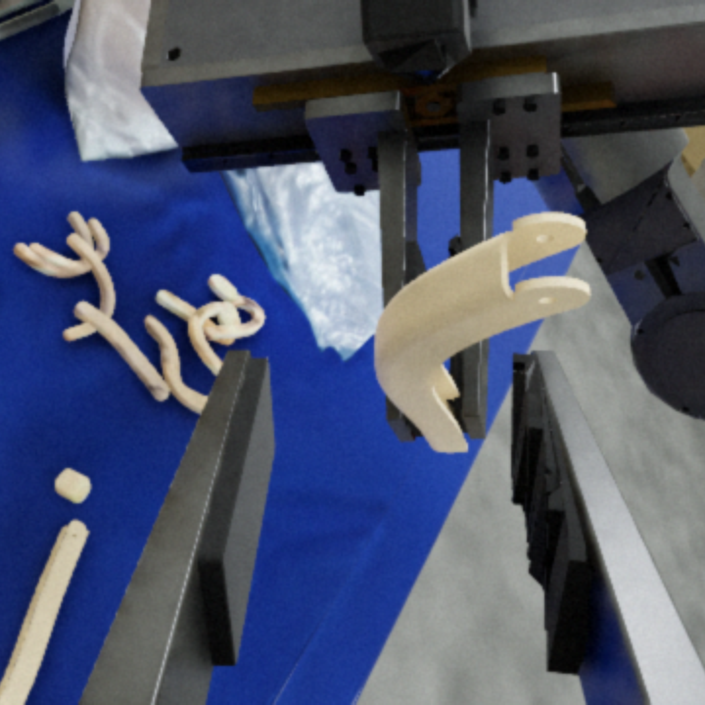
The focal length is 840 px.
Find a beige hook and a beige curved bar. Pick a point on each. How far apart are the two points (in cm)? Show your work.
Beige hook: at (77, 247), depth ≈ 44.1 cm
Beige curved bar: at (443, 318), depth ≈ 11.5 cm
Offset across the image ≈ 17.5 cm
Depth offset = 44.1 − 11.5 = 32.6 cm
Distance = √(offset across the image² + depth offset²) = √(17.5² + 32.6²) = 37.0 cm
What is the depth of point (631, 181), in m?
0.360
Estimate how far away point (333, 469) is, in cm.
51.2
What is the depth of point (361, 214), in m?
0.643
